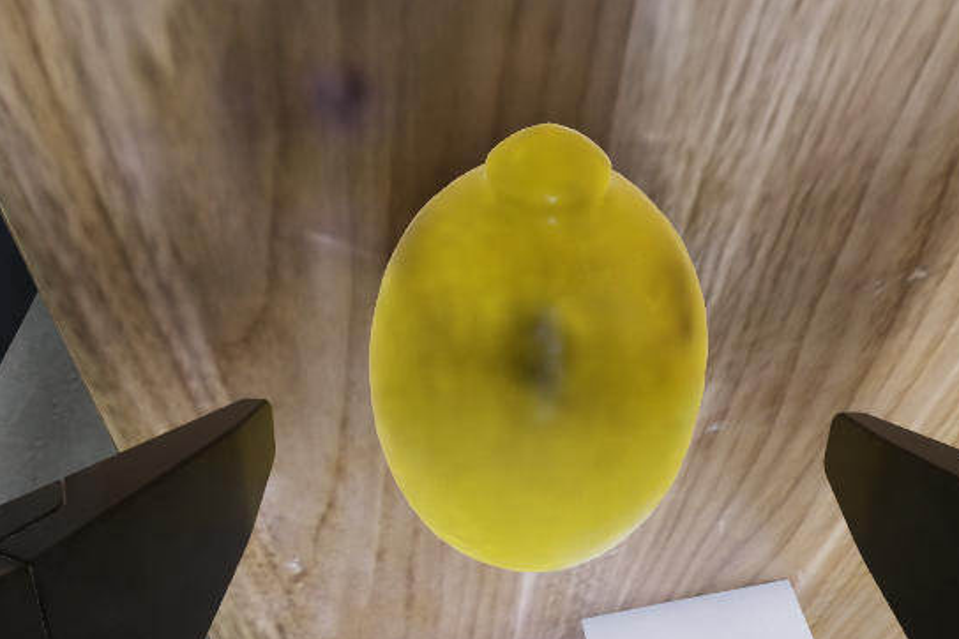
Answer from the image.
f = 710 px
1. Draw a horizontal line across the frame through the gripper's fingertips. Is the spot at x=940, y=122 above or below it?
above
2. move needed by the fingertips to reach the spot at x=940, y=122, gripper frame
right 0.077 m, up 0.044 m, forward 0.044 m
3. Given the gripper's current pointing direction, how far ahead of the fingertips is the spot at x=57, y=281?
0.031 m
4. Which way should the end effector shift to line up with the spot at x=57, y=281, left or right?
left
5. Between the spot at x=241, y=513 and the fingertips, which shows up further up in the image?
the fingertips
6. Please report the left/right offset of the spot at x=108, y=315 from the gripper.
left 0.087 m
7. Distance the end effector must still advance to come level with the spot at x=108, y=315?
0.035 m
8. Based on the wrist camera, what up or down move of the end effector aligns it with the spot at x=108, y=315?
up 0.007 m
